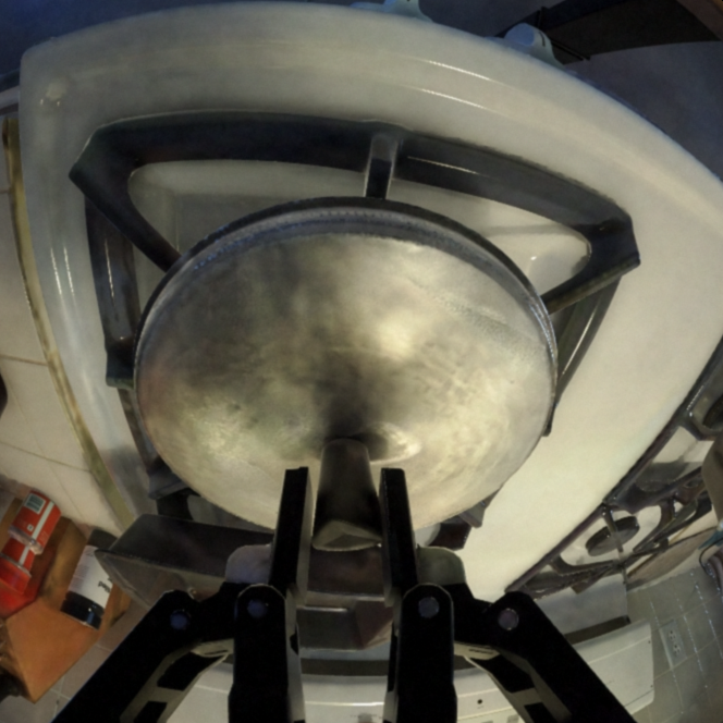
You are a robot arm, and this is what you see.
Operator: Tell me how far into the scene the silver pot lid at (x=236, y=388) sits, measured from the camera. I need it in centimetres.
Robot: Close to 10.3 centimetres.
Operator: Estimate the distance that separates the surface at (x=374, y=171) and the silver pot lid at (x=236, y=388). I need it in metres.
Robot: I'd say 0.079 metres.
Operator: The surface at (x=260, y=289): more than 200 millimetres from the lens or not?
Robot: No.
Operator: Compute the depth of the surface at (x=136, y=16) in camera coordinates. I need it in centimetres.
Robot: I'd say 7.4 centimetres.
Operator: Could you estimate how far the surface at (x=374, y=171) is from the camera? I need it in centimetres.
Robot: The depth is 10.3 centimetres.
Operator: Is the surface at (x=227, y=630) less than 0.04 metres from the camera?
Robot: No.
